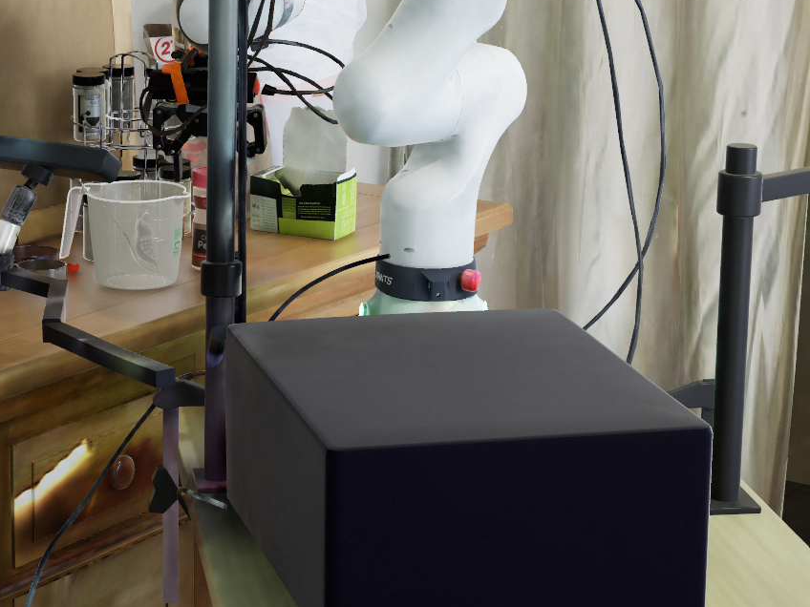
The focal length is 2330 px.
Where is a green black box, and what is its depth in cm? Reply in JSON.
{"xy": [308, 176], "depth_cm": 329.8}
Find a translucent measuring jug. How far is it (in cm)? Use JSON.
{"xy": [144, 228], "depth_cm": 289.9}
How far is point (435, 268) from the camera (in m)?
2.672
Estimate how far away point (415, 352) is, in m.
2.331
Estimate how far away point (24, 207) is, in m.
2.571
